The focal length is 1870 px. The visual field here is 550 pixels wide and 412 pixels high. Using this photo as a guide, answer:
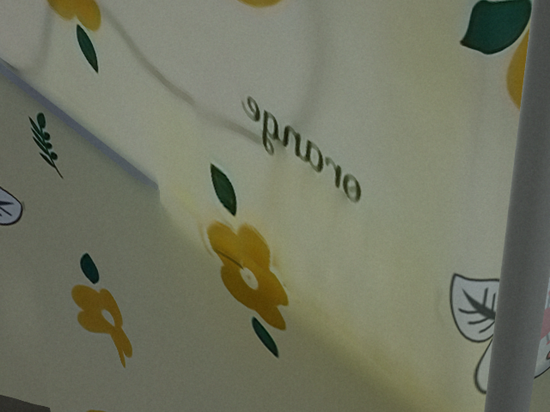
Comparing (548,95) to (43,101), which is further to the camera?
(43,101)

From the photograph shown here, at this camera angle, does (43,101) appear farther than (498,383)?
Yes

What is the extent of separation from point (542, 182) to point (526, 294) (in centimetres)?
7.8

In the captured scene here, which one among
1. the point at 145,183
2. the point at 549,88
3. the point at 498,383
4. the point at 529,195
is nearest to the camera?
the point at 549,88

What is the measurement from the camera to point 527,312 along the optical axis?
0.846m

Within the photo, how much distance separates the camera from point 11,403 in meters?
2.029

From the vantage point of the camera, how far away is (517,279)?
82.9cm

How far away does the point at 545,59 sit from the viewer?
0.721 meters

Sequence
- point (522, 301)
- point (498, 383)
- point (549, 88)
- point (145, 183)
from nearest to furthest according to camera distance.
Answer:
point (549, 88) < point (522, 301) < point (498, 383) < point (145, 183)

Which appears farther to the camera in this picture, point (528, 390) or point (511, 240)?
point (528, 390)

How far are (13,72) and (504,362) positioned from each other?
1.825 feet

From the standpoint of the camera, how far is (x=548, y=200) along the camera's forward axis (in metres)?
0.786

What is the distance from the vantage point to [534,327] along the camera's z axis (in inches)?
33.77

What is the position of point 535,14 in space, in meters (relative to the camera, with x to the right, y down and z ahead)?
(0.099, -0.073, 0.710)

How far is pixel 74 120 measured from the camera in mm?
1292

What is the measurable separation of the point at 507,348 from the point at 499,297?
0.031 m

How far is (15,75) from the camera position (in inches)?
51.98

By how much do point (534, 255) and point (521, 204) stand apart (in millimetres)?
33

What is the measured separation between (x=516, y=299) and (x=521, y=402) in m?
0.084

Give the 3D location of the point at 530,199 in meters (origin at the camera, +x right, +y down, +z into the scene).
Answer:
(0.107, -0.003, 0.785)

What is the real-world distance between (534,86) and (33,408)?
1.365 m

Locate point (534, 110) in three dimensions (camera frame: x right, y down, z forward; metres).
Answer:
(0.103, -0.038, 0.745)

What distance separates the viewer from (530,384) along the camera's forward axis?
899mm
